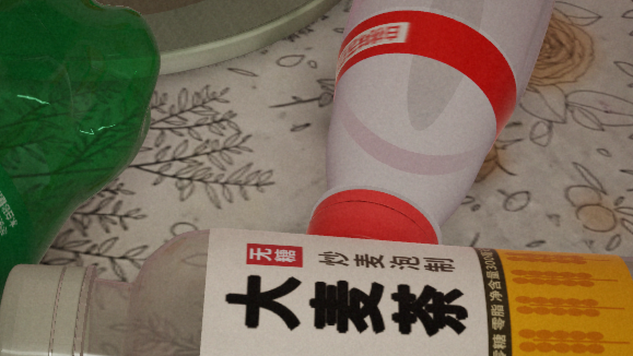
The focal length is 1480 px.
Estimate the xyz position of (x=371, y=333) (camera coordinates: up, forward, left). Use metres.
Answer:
(-0.030, 0.287, -0.011)

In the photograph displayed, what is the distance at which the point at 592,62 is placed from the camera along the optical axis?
44.4 centimetres

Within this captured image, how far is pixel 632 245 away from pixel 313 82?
101 millimetres

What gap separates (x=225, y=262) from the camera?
29.5cm

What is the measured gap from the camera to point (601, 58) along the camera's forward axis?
1.463 ft

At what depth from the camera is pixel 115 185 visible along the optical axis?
386mm

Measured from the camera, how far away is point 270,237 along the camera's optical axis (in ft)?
1.003

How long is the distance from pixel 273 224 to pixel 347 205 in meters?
0.050

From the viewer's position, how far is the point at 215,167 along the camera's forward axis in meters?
0.395

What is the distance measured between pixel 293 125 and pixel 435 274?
0.394 ft

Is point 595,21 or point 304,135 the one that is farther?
point 595,21

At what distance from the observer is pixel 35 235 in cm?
32.7

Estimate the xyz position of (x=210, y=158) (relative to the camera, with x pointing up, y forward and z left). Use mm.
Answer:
(5, 397, 28)

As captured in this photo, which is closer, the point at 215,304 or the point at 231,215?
the point at 215,304

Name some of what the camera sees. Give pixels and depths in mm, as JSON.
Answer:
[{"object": "plastic bottle", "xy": [399, 81], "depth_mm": 360}]

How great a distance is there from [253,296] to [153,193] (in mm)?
102

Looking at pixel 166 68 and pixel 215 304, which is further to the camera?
pixel 166 68

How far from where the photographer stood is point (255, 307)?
0.943ft
